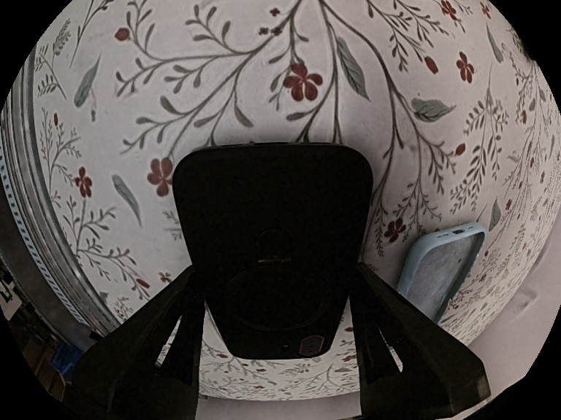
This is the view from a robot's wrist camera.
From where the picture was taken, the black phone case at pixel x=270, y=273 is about 8 centimetres away.
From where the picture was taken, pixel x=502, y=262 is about 13 centimetres away.
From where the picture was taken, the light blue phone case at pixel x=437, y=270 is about 12 centimetres away.
